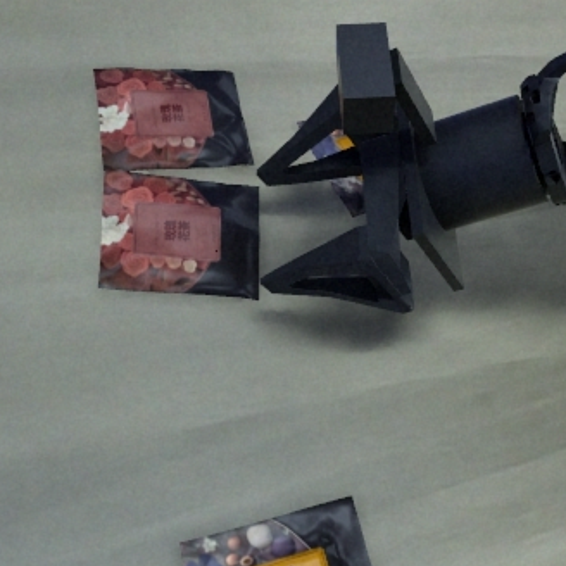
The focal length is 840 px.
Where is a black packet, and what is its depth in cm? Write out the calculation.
Position in the image: (154, 247)
Edge pixels: (101, 228), (260, 239)
Size in pixels = √((260 − 101)² + (239 − 228)²) = 159 px
Real size ≈ 9.2 cm
Depth = focal length × real size / size in pixels = 840 × 9.2 / 159 = 48.6 cm
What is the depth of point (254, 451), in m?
0.446
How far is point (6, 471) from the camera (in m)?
0.404
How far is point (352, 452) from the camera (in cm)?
46.2
